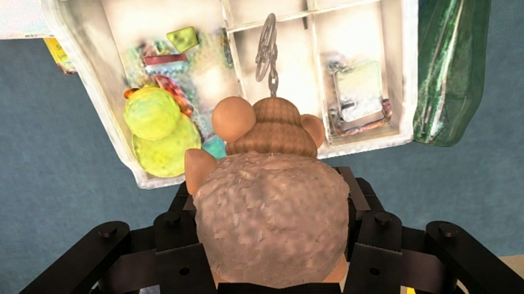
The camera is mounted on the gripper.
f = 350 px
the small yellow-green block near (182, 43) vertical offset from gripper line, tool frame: up 2 inches
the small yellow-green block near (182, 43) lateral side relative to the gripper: left
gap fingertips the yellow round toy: 5 inches
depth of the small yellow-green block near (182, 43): 10 inches
